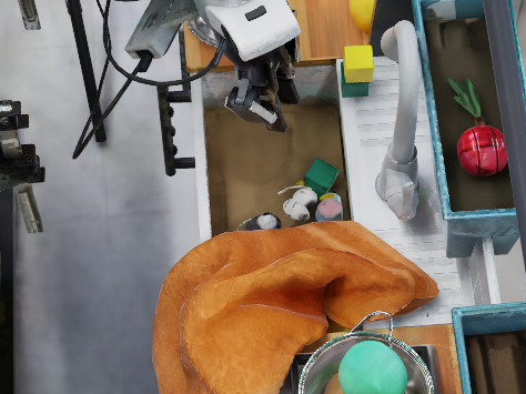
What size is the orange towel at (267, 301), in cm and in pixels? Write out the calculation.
True size ≈ 26.9 cm
Endpoints: (155, 372), (374, 235)
Size in pixels = √((374 − 155)² + (372 − 235)²) = 258 px
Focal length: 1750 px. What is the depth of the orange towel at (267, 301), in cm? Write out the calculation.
Distance = focal length × true size ÷ size in pixels = 1750 × 26.9 ÷ 258 = 182.5 cm
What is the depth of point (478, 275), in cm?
175.3
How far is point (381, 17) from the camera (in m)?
1.857
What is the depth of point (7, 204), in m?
2.419
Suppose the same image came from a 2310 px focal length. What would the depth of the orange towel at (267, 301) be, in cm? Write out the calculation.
Distance = focal length × true size ÷ size in pixels = 2310 × 26.9 ÷ 258 = 240.8 cm
